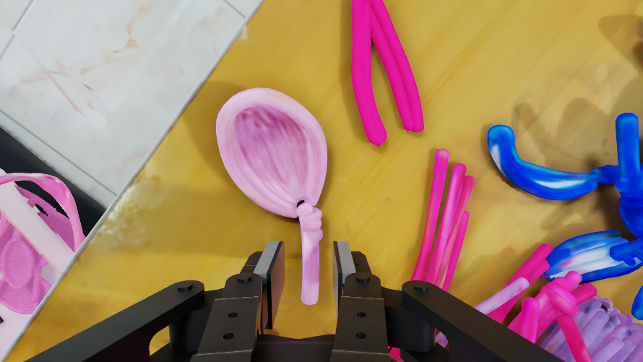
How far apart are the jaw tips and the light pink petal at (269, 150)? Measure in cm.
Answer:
5.7 cm
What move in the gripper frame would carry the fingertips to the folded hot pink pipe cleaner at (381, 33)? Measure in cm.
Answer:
3.4 cm to the right, then 10.3 cm up, then 2.4 cm forward
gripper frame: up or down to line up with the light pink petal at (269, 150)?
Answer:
Up
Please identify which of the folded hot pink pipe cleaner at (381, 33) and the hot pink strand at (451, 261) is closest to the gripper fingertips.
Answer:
The hot pink strand
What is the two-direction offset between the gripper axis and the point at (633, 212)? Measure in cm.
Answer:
15.0 cm to the right, then 2.2 cm up
